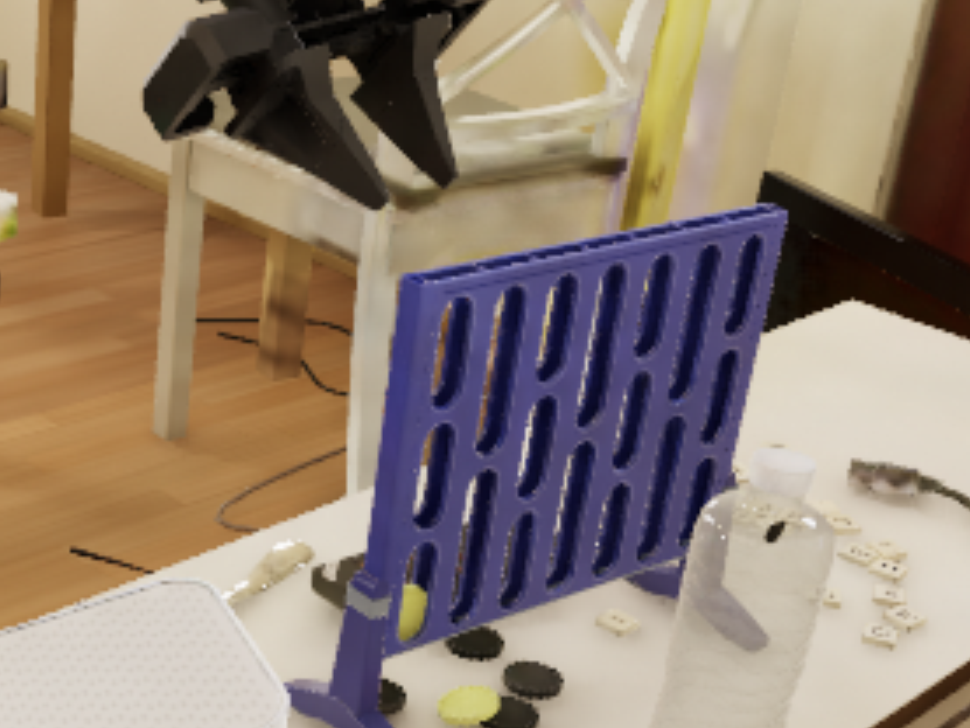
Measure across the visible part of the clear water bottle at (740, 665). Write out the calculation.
Real span ≈ 6.0 cm
Edge pixels: (669, 648), (798, 680)
Apparent span = sqrt((798 - 669)^2 + (680 - 648)^2) = 133 px
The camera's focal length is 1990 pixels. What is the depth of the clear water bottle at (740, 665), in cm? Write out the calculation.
Distance = focal length * real span / apparent span = 1990 * 6.0 / 133 = 89.8 cm
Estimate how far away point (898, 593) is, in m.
1.192
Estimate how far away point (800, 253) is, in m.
2.168
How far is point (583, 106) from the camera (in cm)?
243.6
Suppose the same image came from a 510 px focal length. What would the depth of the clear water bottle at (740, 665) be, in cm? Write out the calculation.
Distance = focal length * real span / apparent span = 510 * 6.0 / 133 = 23.0 cm
